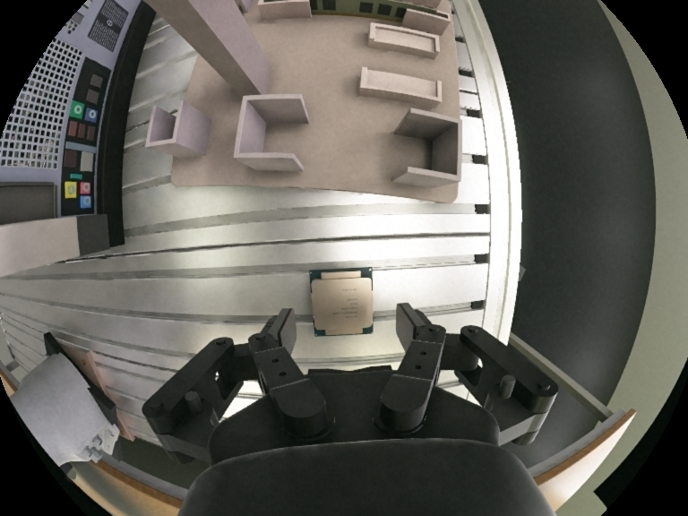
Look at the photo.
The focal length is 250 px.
In camera coordinates, the surface at column 267, row 10 has a depth of 122mm.
The distance from the camera to the surface at column 205, row 173 is 158mm.
Looking at the grey parts holder tray @ column 394, row 88 and the surface at column 443, row 273, the camera sits closer to the grey parts holder tray @ column 394, row 88.
Relative to the camera, the silver cpu @ column 338, row 290 sits at a depth of 176mm.
The estimated depth of the surface at column 290, row 171 from the camera is 160mm.
